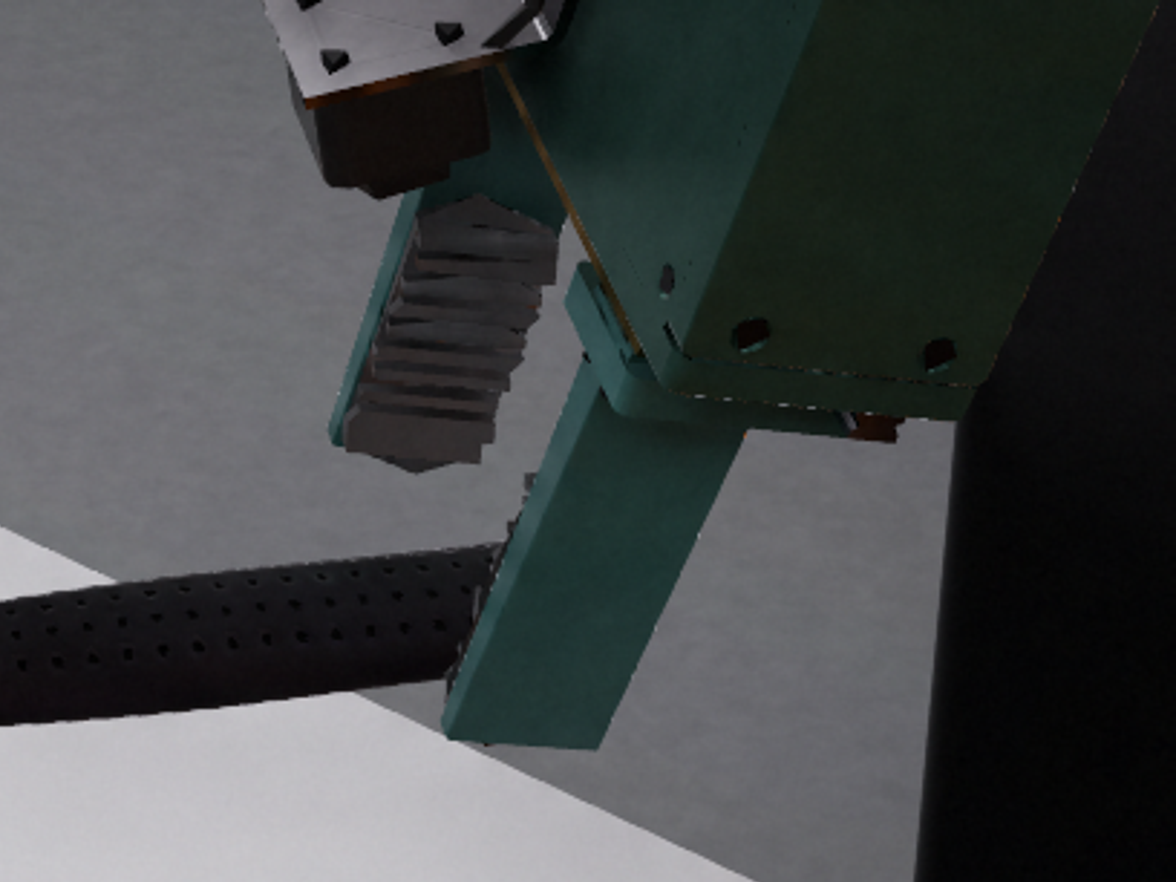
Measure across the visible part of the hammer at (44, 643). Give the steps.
True size ≈ 2.1 cm
Edges: (39, 594), (53, 722)
Size in pixels = sqrt((53 - 39)^2 + (722 - 594)^2) = 129 px
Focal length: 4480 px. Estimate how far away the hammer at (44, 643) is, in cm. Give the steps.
Depth = focal length * true size / size in pixels = 4480 * 2.1 / 129 = 72.9 cm
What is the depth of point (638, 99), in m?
0.58
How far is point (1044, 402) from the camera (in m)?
1.01
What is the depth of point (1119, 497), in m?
1.00
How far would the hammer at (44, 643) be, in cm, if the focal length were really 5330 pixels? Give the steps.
Depth = focal length * true size / size in pixels = 5330 * 2.1 / 129 = 86.8 cm
